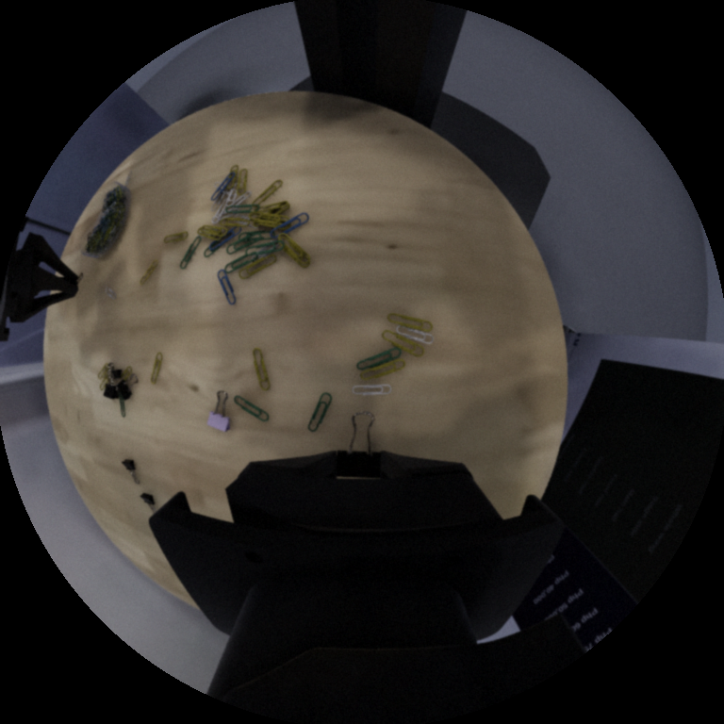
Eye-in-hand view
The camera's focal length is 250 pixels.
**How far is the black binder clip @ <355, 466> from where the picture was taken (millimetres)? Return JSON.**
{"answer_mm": 136}

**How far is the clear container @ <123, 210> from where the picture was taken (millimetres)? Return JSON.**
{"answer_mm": 161}

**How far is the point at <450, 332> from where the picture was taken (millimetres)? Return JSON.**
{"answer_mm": 180}

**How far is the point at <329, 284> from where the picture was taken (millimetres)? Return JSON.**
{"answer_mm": 178}

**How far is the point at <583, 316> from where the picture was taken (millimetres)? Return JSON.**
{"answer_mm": 592}

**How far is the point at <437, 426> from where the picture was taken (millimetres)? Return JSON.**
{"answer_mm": 186}

